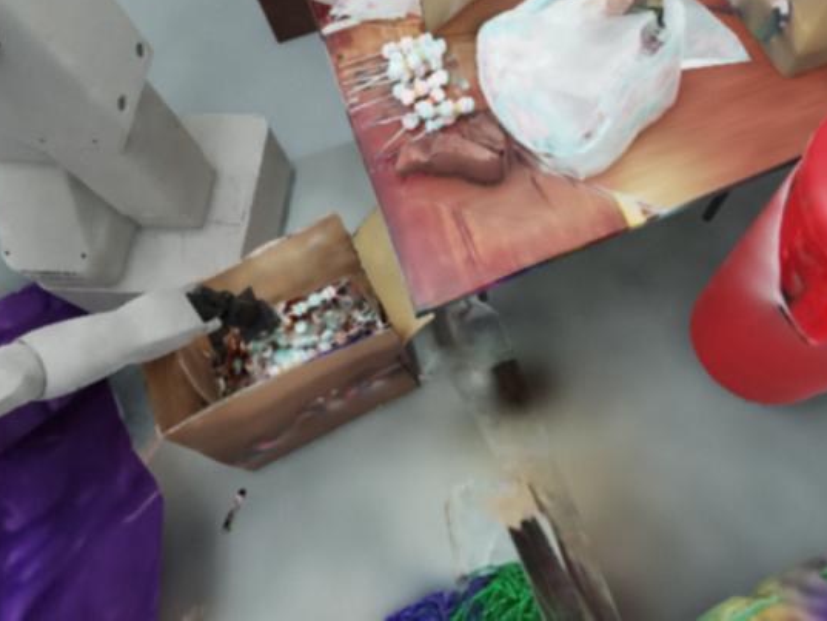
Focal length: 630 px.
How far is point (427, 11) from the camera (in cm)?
117.5
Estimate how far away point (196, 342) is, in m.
1.506
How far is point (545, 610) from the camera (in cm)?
129.9
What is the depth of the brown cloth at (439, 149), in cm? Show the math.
Real span ≈ 18.2 cm
Edge pixels: (400, 149), (506, 149)
Span in pixels = 506 - 400 = 106 px
Distance = focal length · real span / span in pixels = 630 · 18.2 / 106 = 108.2 cm
